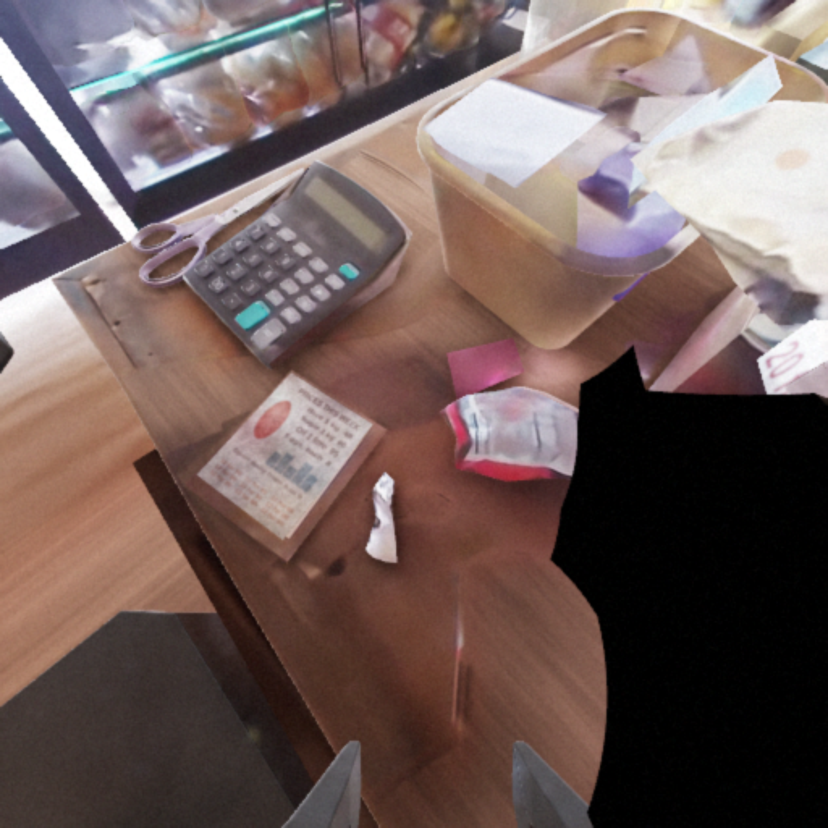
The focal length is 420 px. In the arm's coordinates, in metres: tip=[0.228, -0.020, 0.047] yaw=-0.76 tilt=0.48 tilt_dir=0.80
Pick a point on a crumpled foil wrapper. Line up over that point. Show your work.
Crumpled foil wrapper: pixel (387, 544)
Where the gripper would land: (422, 681)
Error right in the picture ≈ -0.021 m
Error up in the picture ≈ 0.070 m
Picture right, in the arm's axes = (cos(yaw), sin(yaw)) = (cos(-0.76), sin(-0.76)) = (0.725, -0.689)
Picture up, in the arm's axes = (-sin(yaw), cos(yaw)) = (0.689, 0.725)
Move = error right * picture right + error up * picture up = -0.021 * (0.725, -0.689) + 0.070 * (0.689, 0.725) = (0.033, 0.065) m
Target = tip + move = (0.228, -0.020) + (0.033, 0.065) = (0.261, 0.045) m
Length of the move = sqrt(0.033^2 + 0.065^2) = 0.073 m
Lined up already (within 0.02 m)? 0.073 >= 0.02, so no
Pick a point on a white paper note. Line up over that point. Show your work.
White paper note: pixel (479, 128)
Where the gripper would land: (422, 681)
Error right in the picture ≈ 0.032 m
Error up in the picture ≈ 0.291 m
Picture right, in the arm's axes = (cos(yaw), sin(yaw)) = (cos(-0.76), sin(-0.76)) = (0.725, -0.689)
Picture up, in the arm's axes = (-sin(yaw), cos(yaw)) = (0.689, 0.725)
Move = error right * picture right + error up * picture up = 0.032 * (0.725, -0.689) + 0.291 * (0.689, 0.725) = (0.224, 0.189) m
Target = tip + move = (0.228, -0.020) + (0.224, 0.189) = (0.452, 0.169) m
Length of the move = sqrt(0.224^2 + 0.189^2) = 0.293 m
Lined up already (within 0.02 m)? 0.293 >= 0.02, so no
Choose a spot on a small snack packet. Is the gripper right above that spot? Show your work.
Small snack packet: pixel (523, 427)
Where the gripper would land: (422, 681)
Error right in the picture ≈ 0.059 m
Error up in the picture ≈ 0.131 m
Picture right, in the arm's axes = (cos(yaw), sin(yaw)) = (cos(-0.76), sin(-0.76)) = (0.725, -0.689)
Picture up, in the arm's axes = (-sin(yaw), cos(yaw)) = (0.689, 0.725)
Move = error right * picture right + error up * picture up = 0.059 * (0.725, -0.689) + 0.131 * (0.689, 0.725) = (0.133, 0.054) m
Target = tip + move = (0.228, -0.020) + (0.133, 0.054) = (0.361, 0.034) m
Length of the move = sqrt(0.133^2 + 0.054^2) = 0.144 m
Lined up (within 0.02 m)? 0.144 >= 0.02, so no
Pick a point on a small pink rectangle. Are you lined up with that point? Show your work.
Small pink rectangle: pixel (471, 374)
Where the gripper would land: (422, 681)
Error right in the picture ≈ 0.036 m
Error up in the picture ≈ 0.190 m
Picture right, in the arm's axes = (cos(yaw), sin(yaw)) = (cos(-0.76), sin(-0.76)) = (0.725, -0.689)
Picture up, in the arm's axes = (-sin(yaw), cos(yaw)) = (0.689, 0.725)
Move = error right * picture right + error up * picture up = 0.036 * (0.725, -0.689) + 0.190 * (0.689, 0.725) = (0.157, 0.113) m
Target = tip + move = (0.228, -0.020) + (0.157, 0.113) = (0.385, 0.093) m
Length of the move = sqrt(0.157^2 + 0.113^2) = 0.193 m
Lined up (within 0.02 m)? 0.193 >= 0.02, so no
